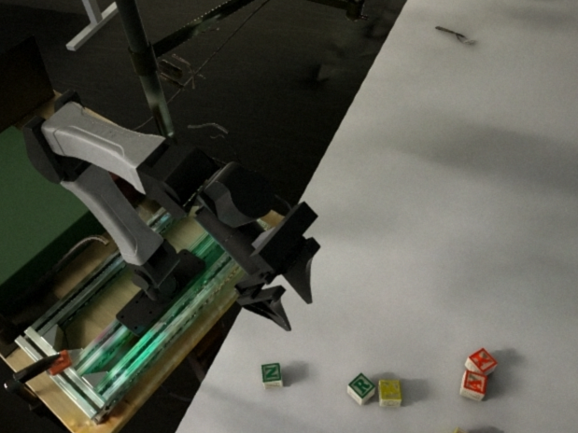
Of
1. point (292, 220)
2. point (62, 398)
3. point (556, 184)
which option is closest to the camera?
point (292, 220)

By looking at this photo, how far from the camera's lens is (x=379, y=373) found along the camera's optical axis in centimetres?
84.5

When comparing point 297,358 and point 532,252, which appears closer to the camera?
point 297,358

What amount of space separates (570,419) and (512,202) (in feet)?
1.35

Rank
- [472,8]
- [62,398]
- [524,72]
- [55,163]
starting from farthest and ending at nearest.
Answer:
[472,8] → [524,72] → [62,398] → [55,163]

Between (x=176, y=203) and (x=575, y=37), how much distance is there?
1208 millimetres

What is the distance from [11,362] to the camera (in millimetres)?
976

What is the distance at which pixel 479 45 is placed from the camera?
1377mm

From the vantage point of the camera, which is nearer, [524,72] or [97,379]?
[97,379]

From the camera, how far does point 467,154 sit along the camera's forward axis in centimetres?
113.5

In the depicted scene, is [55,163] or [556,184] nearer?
[55,163]

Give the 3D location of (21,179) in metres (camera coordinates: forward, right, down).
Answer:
(1.164, -0.630, -0.087)

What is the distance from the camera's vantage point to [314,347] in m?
0.88

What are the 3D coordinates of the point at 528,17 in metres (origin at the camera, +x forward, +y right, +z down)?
(1.437, 0.633, -0.533)

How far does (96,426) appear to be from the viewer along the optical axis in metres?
0.90

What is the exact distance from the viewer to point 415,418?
79.9 centimetres

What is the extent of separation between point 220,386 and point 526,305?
0.53 m

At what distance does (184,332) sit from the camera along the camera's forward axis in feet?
3.28

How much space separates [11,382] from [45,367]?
6.0cm

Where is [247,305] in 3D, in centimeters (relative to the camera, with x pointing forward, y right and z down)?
(69.7, -5.7, 12.1)

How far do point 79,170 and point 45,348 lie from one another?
1.283 feet

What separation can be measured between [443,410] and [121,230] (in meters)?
0.58

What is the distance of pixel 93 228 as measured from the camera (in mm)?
1126
